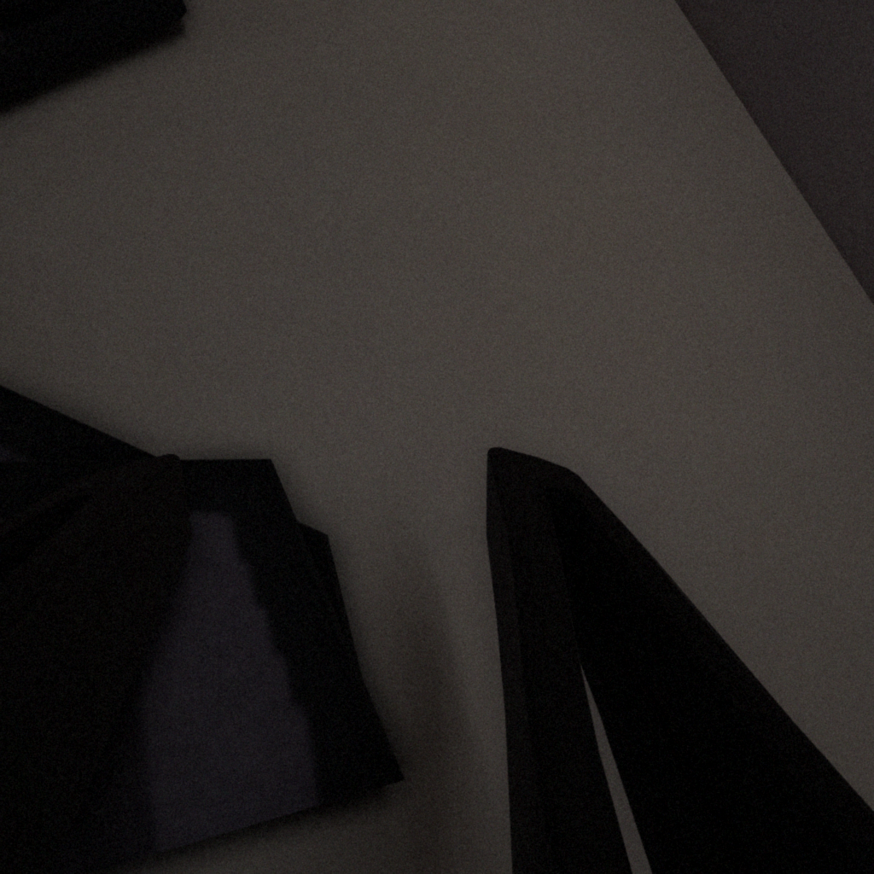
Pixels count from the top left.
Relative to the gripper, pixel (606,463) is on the right.
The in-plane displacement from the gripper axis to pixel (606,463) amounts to 36 mm right and 17 mm down.
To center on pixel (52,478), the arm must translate left.
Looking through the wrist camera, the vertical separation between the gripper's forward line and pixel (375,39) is 48 mm up.
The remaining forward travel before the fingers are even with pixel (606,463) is 45 mm.
